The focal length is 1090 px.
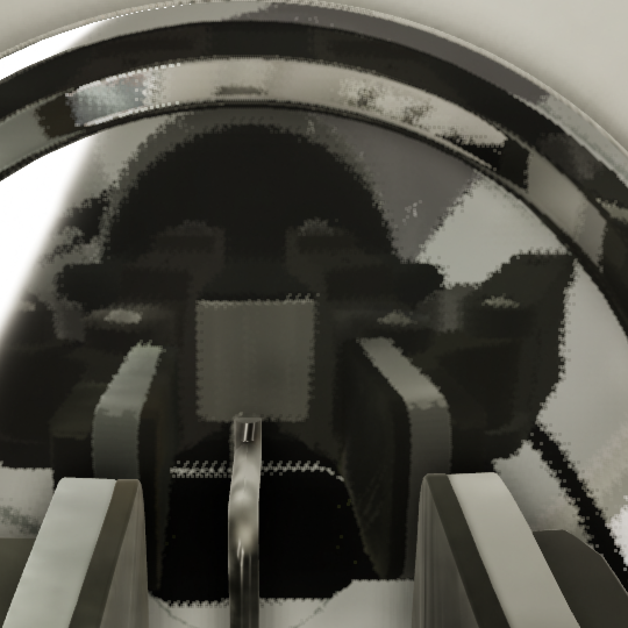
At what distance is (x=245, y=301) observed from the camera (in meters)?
0.10

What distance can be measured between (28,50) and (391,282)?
0.04 meters

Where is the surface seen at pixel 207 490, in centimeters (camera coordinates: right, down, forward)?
(-1.0, 1.7, 10.5)

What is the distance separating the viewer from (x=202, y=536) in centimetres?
10.6

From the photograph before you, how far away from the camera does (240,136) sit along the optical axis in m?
0.10

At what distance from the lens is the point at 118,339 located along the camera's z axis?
0.10 m

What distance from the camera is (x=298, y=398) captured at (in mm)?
103

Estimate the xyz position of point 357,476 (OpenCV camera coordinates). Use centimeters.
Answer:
(0.4, 1.6, 10.5)

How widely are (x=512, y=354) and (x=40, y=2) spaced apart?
0.05 metres

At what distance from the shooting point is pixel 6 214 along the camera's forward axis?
0.10m

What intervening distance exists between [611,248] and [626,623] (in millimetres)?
37

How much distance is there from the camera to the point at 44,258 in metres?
0.10

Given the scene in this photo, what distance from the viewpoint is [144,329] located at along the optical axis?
10.1 centimetres

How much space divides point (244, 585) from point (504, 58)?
51 millimetres

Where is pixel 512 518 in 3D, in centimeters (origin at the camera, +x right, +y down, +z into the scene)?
(1.6, 1.6, 8.5)

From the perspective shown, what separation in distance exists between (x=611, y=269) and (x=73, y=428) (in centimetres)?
5.2

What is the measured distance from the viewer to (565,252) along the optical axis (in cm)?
10.2
